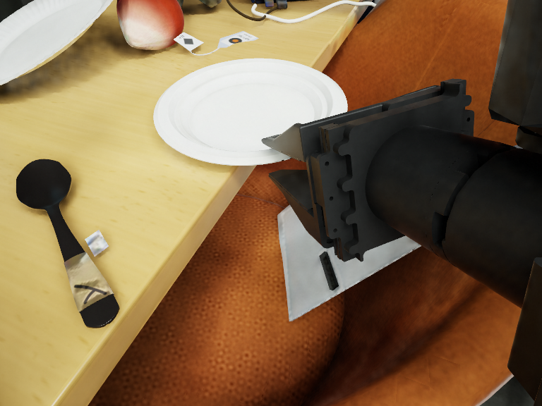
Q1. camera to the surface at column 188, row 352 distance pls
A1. Roughly 472 mm

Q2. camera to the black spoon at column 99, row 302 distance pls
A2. Roughly 209 mm

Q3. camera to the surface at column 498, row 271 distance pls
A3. Roughly 127 mm

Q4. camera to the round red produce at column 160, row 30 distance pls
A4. Roughly 415 mm

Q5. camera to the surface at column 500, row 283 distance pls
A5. Roughly 129 mm

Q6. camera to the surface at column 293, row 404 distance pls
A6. Roughly 443 mm

